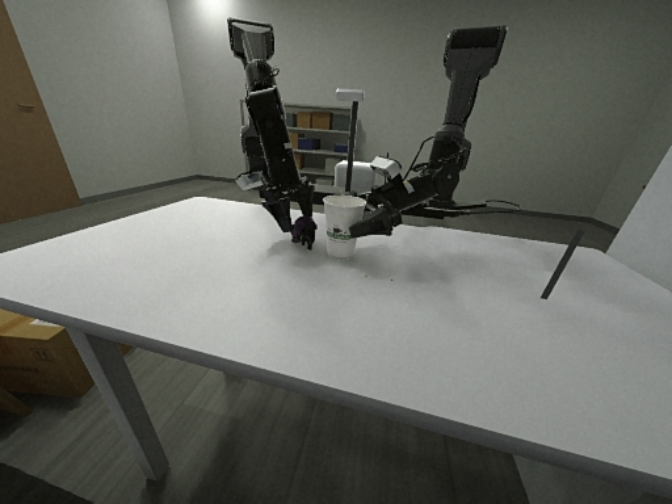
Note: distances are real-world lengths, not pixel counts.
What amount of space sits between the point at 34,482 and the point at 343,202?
120.0cm

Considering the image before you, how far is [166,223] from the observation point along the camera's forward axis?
621 mm

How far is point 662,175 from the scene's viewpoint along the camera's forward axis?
1.753 ft

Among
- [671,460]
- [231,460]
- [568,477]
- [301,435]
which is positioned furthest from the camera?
[301,435]

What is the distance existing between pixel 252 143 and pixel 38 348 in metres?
0.99

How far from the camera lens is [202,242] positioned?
1.774 feet

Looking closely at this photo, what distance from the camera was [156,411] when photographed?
3.009 ft

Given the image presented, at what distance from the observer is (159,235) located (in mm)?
556

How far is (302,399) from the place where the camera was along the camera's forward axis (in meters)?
0.99

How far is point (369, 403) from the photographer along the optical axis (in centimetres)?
25.1

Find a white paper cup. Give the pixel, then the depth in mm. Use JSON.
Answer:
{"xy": [339, 208], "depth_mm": 448}

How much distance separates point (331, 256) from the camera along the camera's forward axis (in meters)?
0.51

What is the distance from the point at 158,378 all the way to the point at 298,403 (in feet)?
1.98

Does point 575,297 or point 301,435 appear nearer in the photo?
point 575,297

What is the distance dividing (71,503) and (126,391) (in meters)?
0.44

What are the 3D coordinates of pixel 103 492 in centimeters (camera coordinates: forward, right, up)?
(71.0, -67.0, -69.2)

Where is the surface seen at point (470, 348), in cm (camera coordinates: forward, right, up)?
(31.5, 17.2, -12.3)
